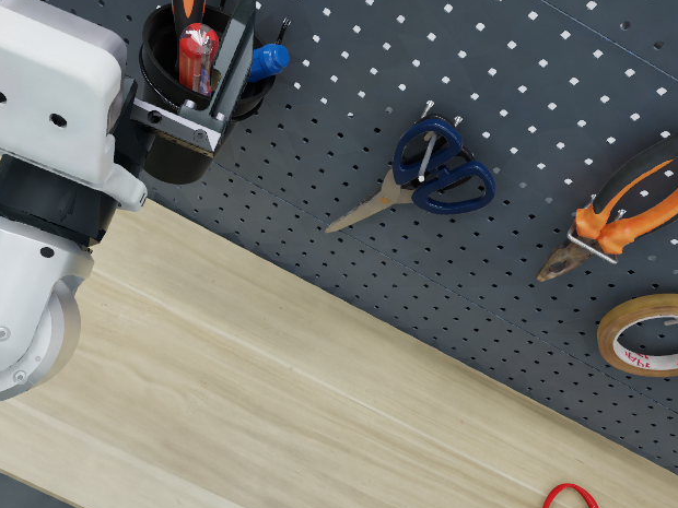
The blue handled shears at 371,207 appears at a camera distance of 55 centimeters.
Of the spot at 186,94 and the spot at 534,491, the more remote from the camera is the spot at 534,491.
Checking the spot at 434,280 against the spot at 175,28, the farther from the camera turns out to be the spot at 434,280.
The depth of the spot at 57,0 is 55 centimeters.
